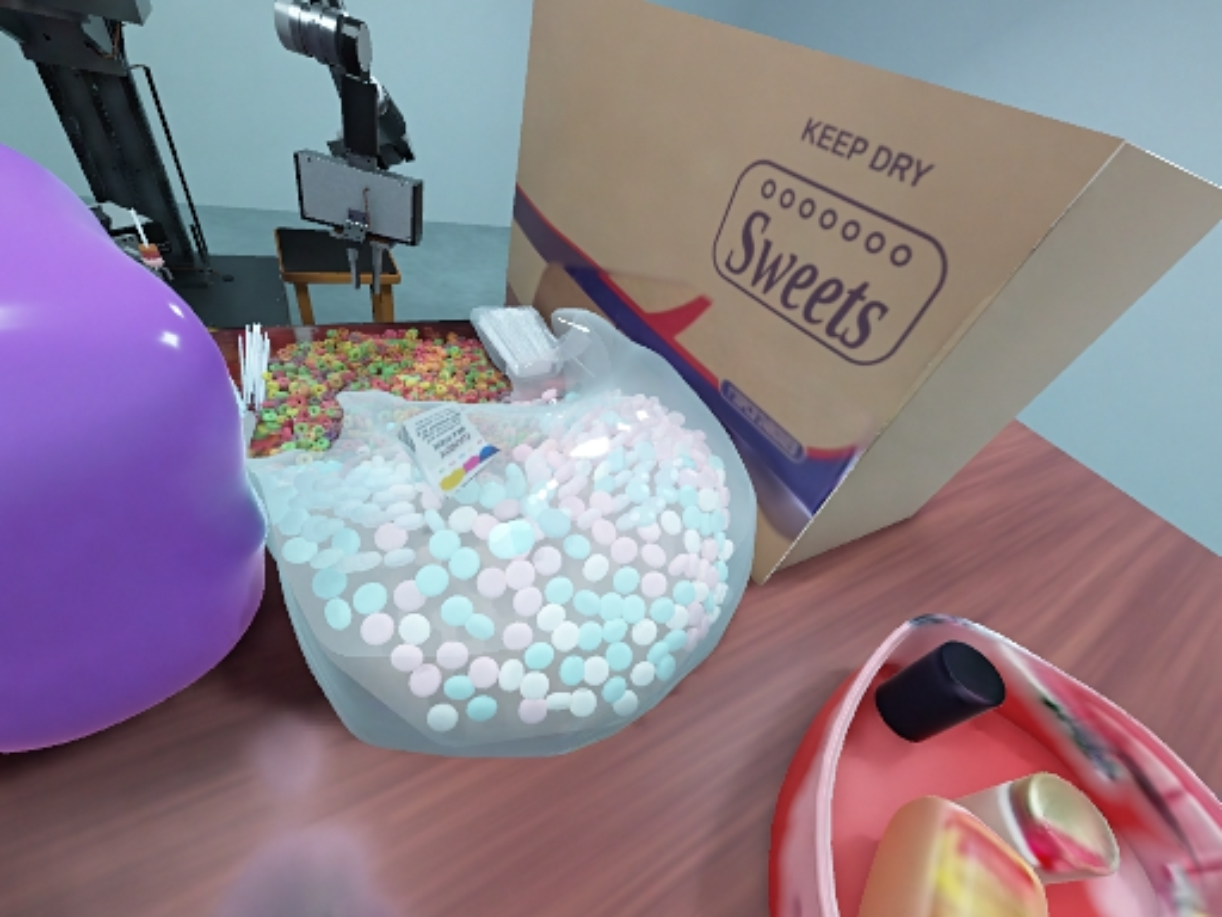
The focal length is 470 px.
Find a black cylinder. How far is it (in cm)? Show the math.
Location: (972, 681)
Opposite edges: (883, 718), (992, 664)
Size in pixels = √((992 − 883)² + (718 − 664)²) = 122 px
Physical size ≈ 12.7 cm
Depth = focal length × physical size ÷ size in pixels = 470 × 12.7 ÷ 122 = 48.9 cm
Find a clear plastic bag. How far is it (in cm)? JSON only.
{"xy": [571, 595], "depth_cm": 36.4}
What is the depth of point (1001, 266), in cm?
37.1
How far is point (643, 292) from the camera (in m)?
0.693
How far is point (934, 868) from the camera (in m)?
0.352
